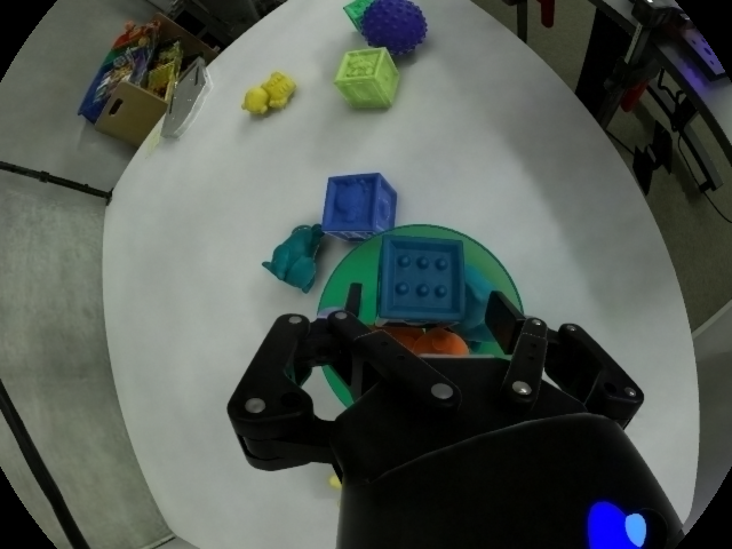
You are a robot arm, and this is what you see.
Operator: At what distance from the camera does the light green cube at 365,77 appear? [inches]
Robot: 10.1 inches
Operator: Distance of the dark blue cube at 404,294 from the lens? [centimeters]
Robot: 17.3 centimeters
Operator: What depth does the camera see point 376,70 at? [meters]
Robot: 0.251 meters
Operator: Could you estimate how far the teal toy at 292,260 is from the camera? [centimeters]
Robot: 28.3 centimeters
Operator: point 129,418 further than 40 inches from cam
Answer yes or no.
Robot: no
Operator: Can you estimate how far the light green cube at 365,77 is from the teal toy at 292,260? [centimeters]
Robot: 21.3 centimeters
